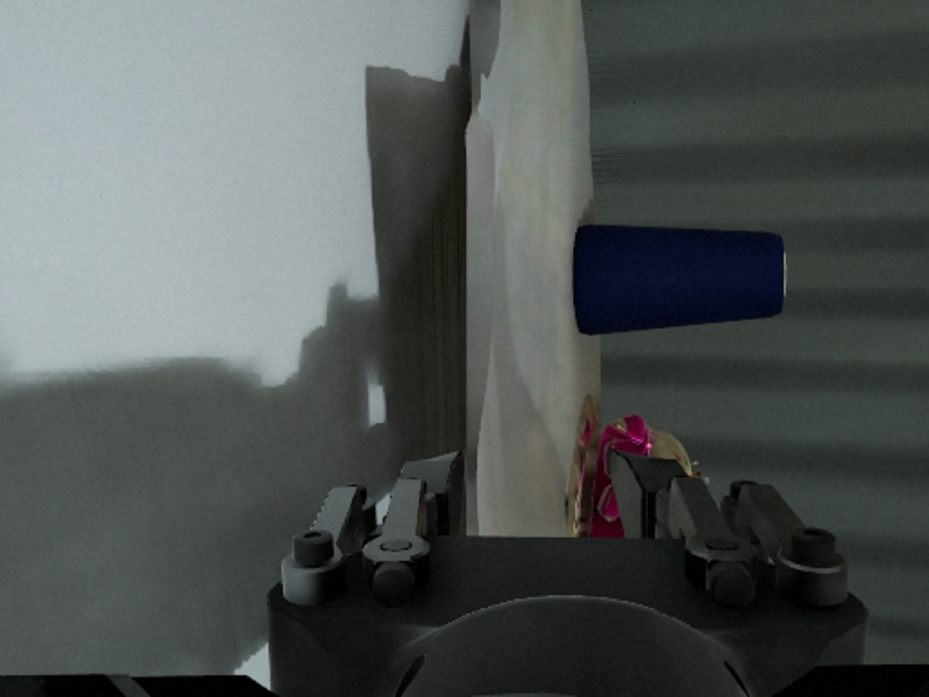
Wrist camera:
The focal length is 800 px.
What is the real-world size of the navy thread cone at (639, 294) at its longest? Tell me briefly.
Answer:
The overall length of the navy thread cone at (639, 294) works out to 10.4 cm.
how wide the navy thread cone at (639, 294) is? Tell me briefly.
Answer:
The navy thread cone at (639, 294) is roughly 5.0 cm across.
